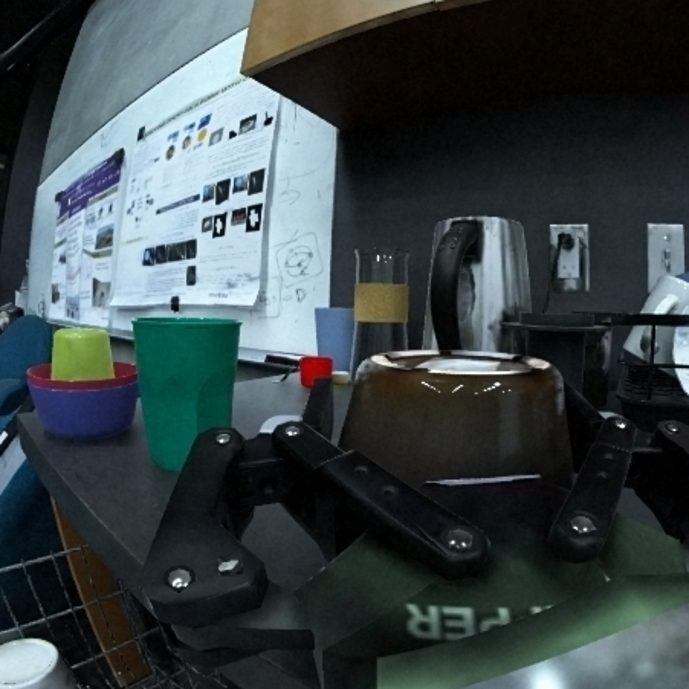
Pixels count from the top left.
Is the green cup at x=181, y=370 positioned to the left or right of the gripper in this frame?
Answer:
Left.
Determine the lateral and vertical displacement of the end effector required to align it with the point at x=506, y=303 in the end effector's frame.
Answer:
Right 0.131 metres / down 0.041 metres.
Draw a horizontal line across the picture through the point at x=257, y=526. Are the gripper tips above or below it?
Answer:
Above.
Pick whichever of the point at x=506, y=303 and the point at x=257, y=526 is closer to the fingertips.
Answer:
The point at x=257, y=526.
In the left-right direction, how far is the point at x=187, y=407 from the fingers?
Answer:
Left 0.155 metres.
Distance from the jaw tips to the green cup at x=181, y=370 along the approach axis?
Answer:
About 0.079 metres.
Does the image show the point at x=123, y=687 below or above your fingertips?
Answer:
Below.
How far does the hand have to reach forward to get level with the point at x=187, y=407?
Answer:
About 0.077 metres.
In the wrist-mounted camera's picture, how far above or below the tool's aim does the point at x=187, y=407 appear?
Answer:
Down 0.057 metres.
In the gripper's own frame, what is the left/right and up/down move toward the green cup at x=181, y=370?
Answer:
Left 0.156 metres / down 0.030 metres.
